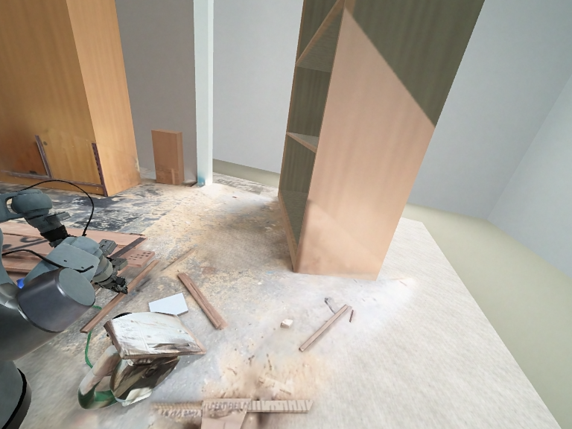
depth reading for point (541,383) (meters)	0.878
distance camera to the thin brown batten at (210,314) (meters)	0.923
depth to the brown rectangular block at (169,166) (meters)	2.283
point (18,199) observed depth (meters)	0.723
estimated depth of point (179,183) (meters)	2.390
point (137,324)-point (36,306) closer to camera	point (36,306)
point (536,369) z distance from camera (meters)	0.934
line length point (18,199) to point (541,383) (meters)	2.102
